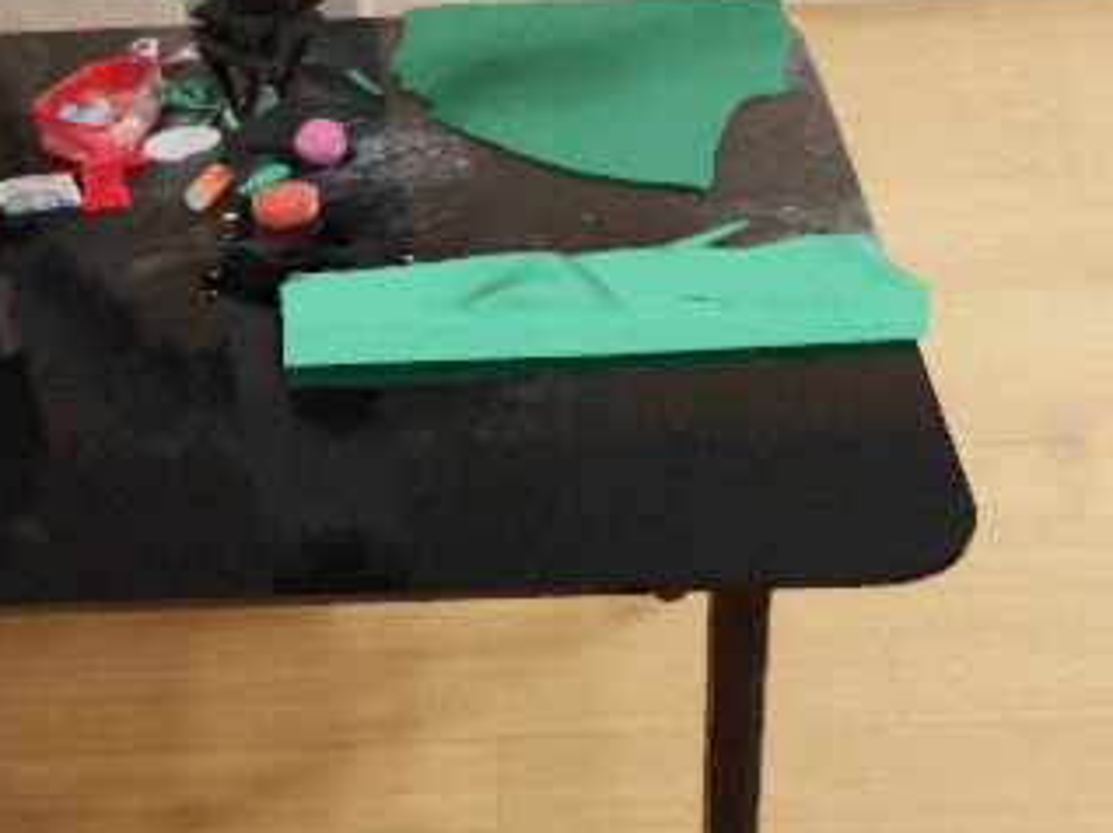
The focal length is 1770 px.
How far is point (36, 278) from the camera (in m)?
1.38
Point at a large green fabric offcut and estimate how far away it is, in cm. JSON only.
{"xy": [572, 299], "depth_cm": 130.4}
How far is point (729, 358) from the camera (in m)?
1.25
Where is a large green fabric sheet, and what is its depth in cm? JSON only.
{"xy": [586, 78], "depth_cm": 162.0}
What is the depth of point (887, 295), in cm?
129.1
